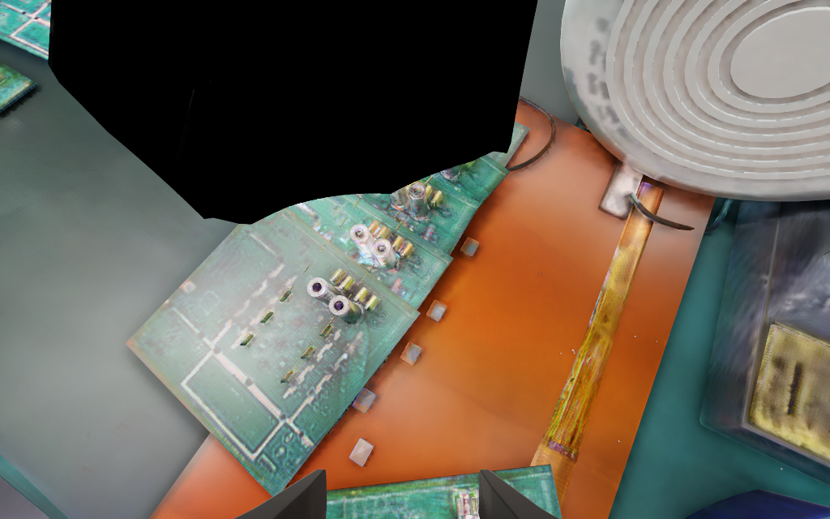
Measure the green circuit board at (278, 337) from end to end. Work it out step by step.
True size ~ 12.3 cm
Opposite edges: (199, 421), (352, 260)
Size in the image = sqrt((352 - 199)**2 + (421 - 260)**2) = 222 px
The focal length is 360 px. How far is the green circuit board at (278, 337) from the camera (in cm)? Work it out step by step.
Distance from the camera = focal length * true size / size in the image = 360 * 12.3 / 222 = 19.9 cm
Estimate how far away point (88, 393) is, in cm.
21.2
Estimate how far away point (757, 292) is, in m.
0.22
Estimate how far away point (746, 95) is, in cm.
17.4
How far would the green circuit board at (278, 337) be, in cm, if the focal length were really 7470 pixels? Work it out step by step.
Distance from the camera = focal length * true size / size in the image = 7470 * 12.3 / 222 = 413.9 cm
